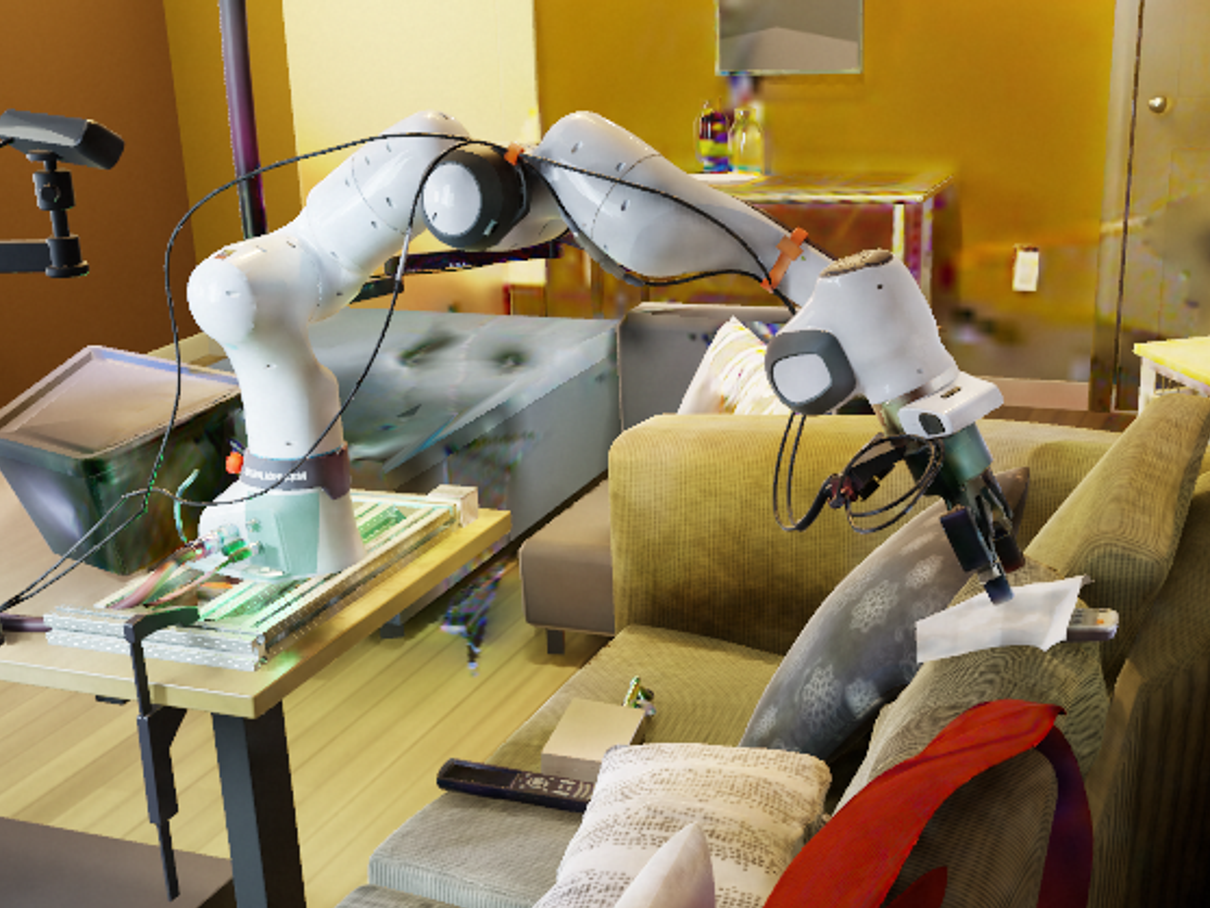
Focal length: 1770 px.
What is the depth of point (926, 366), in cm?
163.4
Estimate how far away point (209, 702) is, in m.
1.892
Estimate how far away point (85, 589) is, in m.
2.182
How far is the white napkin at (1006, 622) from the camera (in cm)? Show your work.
Actual span: about 14.9 cm
Opposite edges: (917, 637), (1073, 611)
Apparent span = sqrt((1073 - 917)^2 + (637 - 611)^2) = 158 px
Distance from the camera = focal length * actual span / apparent span = 1770 * 14.9 / 158 = 166.9 cm
